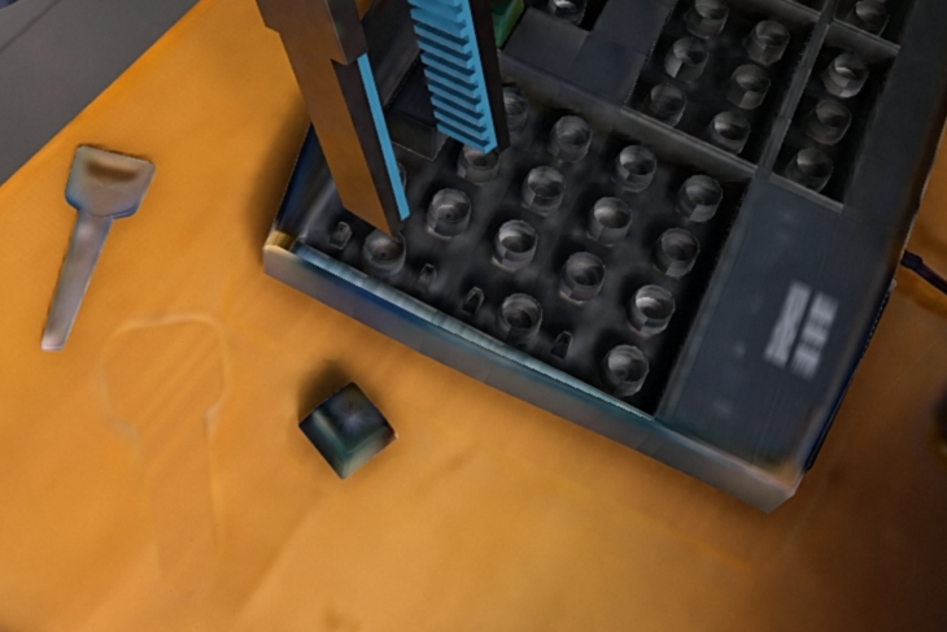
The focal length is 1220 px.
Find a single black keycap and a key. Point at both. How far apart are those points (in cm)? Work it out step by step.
Single black keycap: at (340, 432), depth ≈ 29.1 cm
Key: at (108, 174), depth ≈ 33.2 cm
Offset across the image ≈ 8.9 cm
Depth offset = 33.2 − 29.1 = 4.1 cm
Distance = √(offset across the image² + depth offset²) = √(8.9² + 4.1²) = 9.8 cm
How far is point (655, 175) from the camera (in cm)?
33.7
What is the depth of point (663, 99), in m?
0.350
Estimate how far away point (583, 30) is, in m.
0.349
